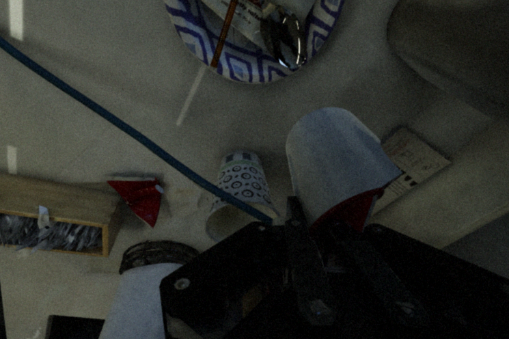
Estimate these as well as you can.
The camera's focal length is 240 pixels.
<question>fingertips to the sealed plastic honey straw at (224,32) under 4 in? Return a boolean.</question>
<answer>False</answer>
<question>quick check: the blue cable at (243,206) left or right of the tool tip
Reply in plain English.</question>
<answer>Relative to my fingers, the blue cable at (243,206) is on my left.</answer>
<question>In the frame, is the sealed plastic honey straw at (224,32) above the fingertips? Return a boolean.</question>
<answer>True.</answer>
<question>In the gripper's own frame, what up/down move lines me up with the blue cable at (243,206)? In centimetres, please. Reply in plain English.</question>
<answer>The TCP, moving up or down in the tool frame to center on the blue cable at (243,206), needs to go 2.5 cm down.</answer>
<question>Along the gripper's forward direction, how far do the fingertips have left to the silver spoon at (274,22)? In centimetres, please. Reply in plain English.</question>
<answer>Ignoring sideways offset, the silver spoon at (274,22) is ahead of the fingertips along the gripper's pointing direction by 8.9 cm.</answer>
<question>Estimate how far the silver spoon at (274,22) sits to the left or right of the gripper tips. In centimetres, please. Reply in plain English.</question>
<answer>To be in line with the silver spoon at (274,22), the fingertips should slide 1.5 cm left.</answer>
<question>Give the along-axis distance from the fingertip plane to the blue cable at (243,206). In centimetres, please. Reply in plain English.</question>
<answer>Measured along the approach axis, the fingertips are short of the blue cable at (243,206) by 5.9 cm.</answer>
